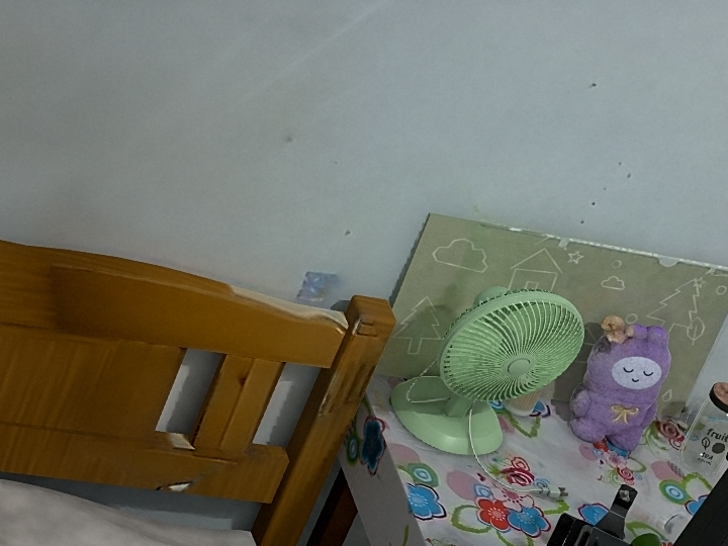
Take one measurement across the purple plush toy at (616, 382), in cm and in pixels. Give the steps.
True span ≈ 12.3 cm
Endpoints: (585, 373), (658, 394)
Apparent span = √((658 − 585)² + (394 − 373)²) = 76 px
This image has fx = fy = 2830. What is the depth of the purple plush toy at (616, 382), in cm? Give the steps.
Distance = focal length × true span ÷ apparent span = 2830 × 12.3 ÷ 76 = 458.0 cm
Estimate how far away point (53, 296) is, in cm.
417.9
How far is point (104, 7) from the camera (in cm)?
397.7
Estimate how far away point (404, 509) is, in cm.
427.4
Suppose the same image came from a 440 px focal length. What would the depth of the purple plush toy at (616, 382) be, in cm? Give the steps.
Distance = focal length × true span ÷ apparent span = 440 × 12.3 ÷ 76 = 71.2 cm
